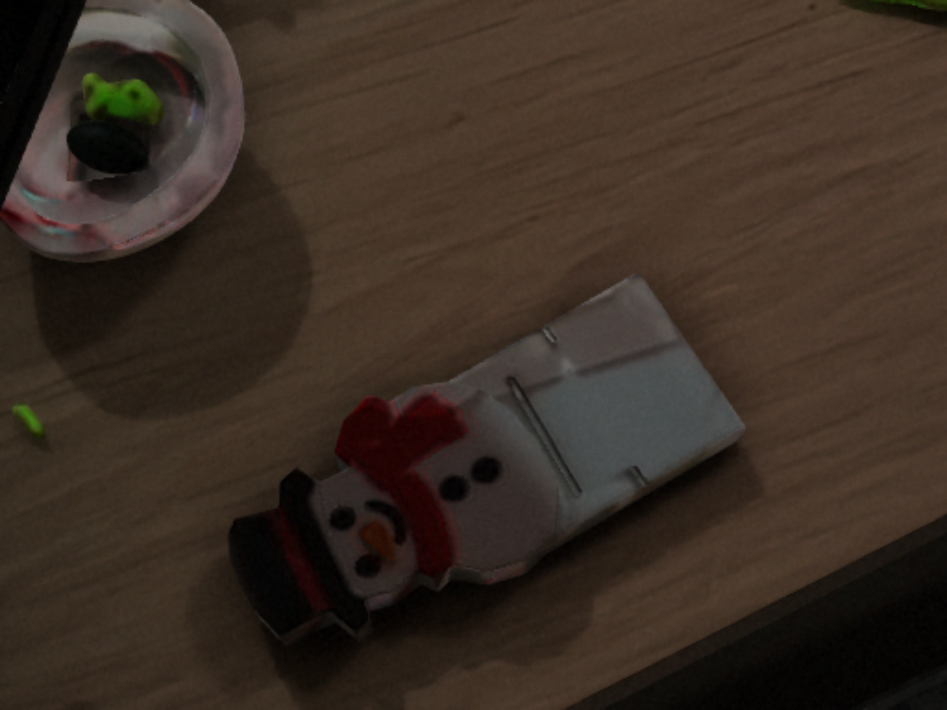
For the snowman seen at (504,440), the width is 0.033 metres.
From where the picture was taken, the snowman seen at (504,440) is about 0.322 metres away.
From the lens, the green scrap seen at (135,106) is about 0.334 metres away.
The maximum extent of the snowman seen at (504,440) is roughly 0.081 metres.
The green scrap seen at (135,106) and the snowman seen at (504,440) sit about 0.081 metres from each other.
